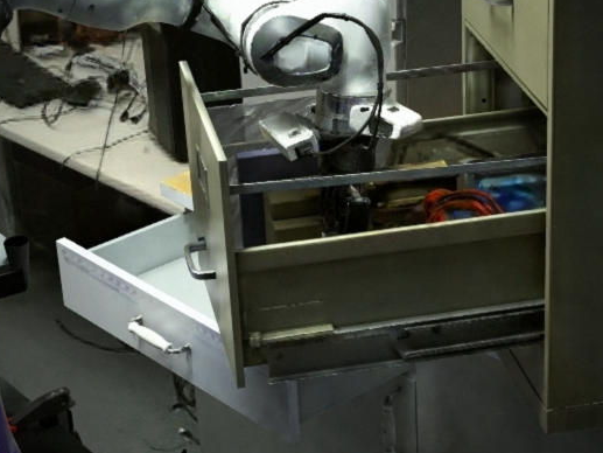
In this image, point column 454, row 97 is behind point column 264, row 22 by roughly 0.73 m.
The distance of point column 324, row 415 from point column 215, row 339 is about 0.37 m.
Checking point column 317, row 404 against point column 153, row 103, the farther from the camera turns out to be point column 153, row 103.
The camera sees point column 215, row 339 at a depth of 2.46 m.
In this photo, of point column 324, row 415 and point column 481, row 330, the more distant one is point column 324, row 415.
The straight-line distance between point column 454, row 97 and point column 264, row 22 is 0.79 m.
